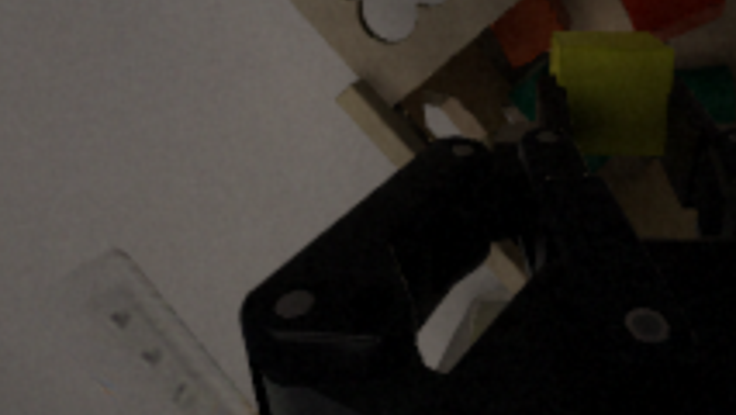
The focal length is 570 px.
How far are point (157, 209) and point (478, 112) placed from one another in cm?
28.3

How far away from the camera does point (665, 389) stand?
6.5cm

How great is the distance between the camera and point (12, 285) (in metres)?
0.547

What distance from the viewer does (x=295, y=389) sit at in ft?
0.287

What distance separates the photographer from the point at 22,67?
17.17 inches

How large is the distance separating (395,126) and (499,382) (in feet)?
0.413

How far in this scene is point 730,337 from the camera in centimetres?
7.1

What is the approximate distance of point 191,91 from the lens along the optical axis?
0.393 m

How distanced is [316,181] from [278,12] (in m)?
0.110

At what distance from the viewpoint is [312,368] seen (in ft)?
0.277

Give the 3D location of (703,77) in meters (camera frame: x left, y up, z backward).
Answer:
(-0.158, 0.059, -0.229)

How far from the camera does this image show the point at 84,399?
22.95 inches

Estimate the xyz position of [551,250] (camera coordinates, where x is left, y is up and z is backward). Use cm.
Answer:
(-3.4, -0.7, -9.9)

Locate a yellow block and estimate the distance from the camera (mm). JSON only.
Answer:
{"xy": [623, 102], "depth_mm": 138}
